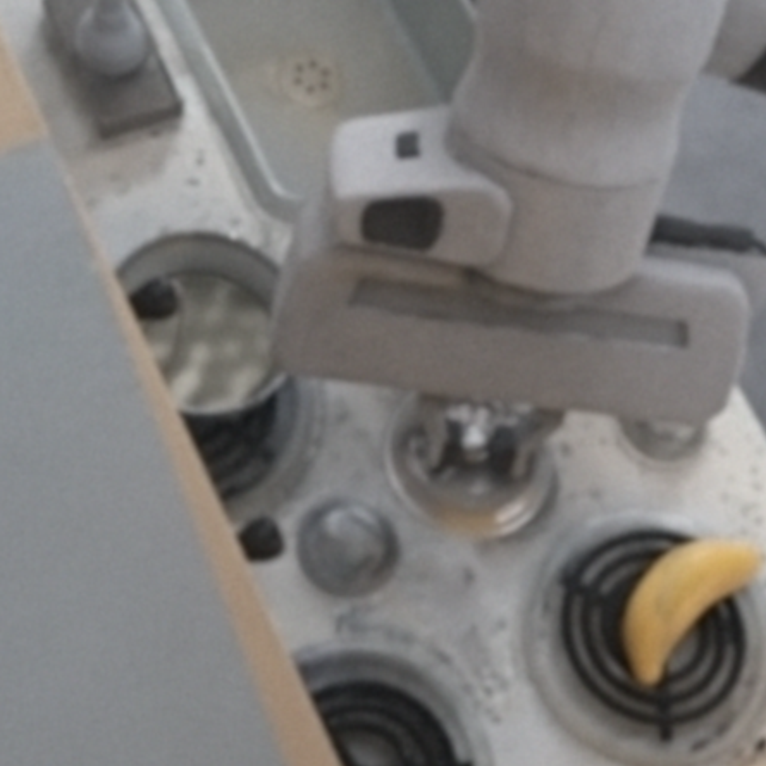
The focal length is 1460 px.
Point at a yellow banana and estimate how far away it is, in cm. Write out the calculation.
Position in the image: (658, 627)
Opposite edges: (628, 652), (733, 542)
Span in the image = sqrt((733 - 628)^2 + (652 - 542)^2) = 152 px
Real span: about 7.4 cm
Depth = focal length * real span / span in the image = 1460 * 7.4 / 152 = 71.1 cm
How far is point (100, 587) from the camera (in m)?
0.46
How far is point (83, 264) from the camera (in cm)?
49.3
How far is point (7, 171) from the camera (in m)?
0.50
